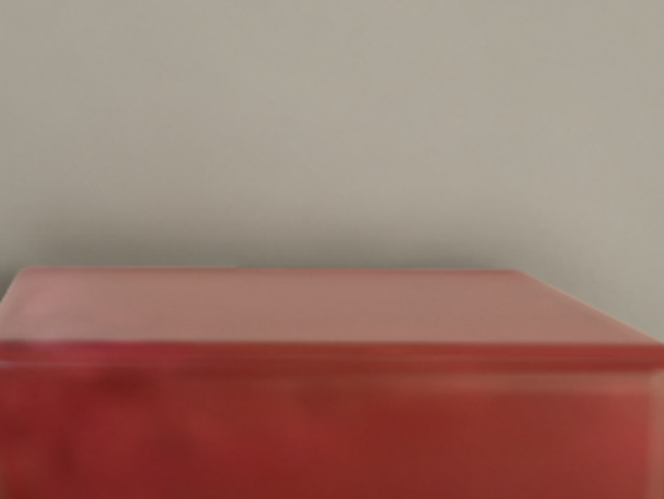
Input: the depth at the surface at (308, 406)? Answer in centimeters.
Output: ~11.5 centimeters
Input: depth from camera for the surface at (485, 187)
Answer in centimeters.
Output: ~16.7 centimeters
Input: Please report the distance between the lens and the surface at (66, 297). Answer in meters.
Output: ~0.137 meters
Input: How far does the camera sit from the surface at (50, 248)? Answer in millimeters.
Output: ~162 millimeters
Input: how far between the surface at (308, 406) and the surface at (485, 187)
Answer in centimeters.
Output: ~5.7 centimeters
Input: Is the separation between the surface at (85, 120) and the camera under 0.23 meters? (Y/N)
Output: Y
